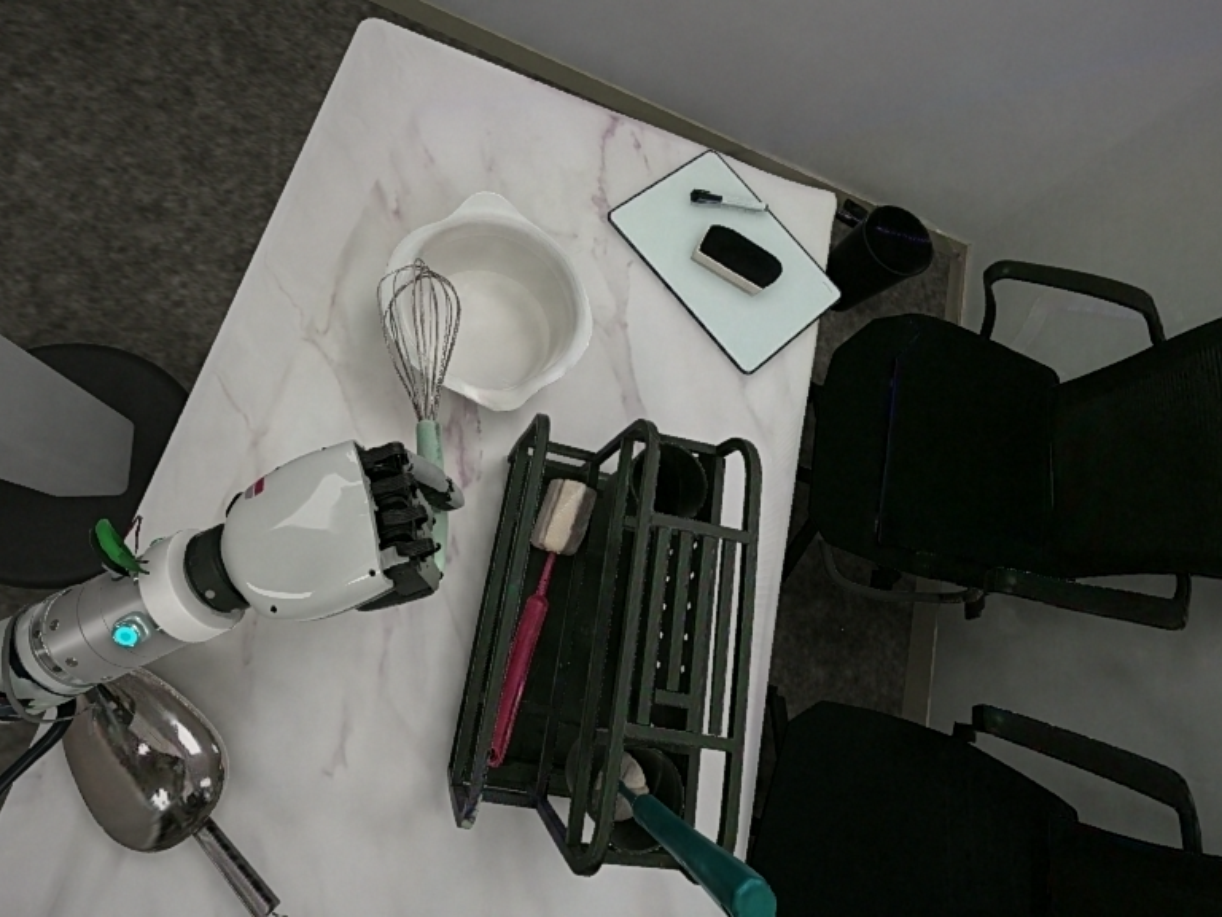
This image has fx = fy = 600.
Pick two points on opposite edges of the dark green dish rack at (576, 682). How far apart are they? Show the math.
Physical span ≈ 35.1 cm
Edges: (587, 876), (620, 433)
Span in the image = √((620 − 587)² + (876 − 433)²) = 444 px
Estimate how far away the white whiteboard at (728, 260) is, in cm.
84.6
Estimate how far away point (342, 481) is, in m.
0.328
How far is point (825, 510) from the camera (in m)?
1.081
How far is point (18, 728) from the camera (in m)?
1.106
